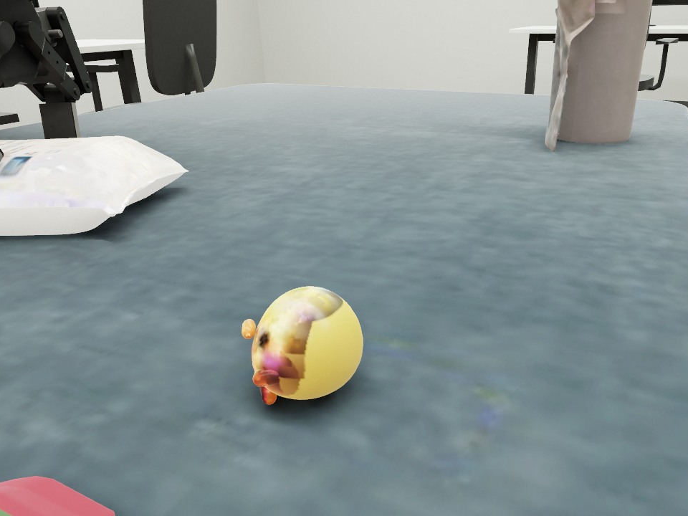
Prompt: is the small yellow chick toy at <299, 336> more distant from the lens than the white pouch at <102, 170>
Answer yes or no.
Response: no

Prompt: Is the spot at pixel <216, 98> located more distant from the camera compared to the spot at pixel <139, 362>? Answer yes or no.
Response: yes

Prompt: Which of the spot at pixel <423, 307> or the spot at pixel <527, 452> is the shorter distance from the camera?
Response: spot at pixel <527, 452>

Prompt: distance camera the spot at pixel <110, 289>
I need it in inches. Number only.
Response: 11

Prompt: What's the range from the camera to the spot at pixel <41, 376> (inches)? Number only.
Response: 8

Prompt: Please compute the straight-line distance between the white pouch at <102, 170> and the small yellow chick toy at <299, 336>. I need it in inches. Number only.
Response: 9

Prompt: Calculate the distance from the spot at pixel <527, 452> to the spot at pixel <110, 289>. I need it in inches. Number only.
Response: 8

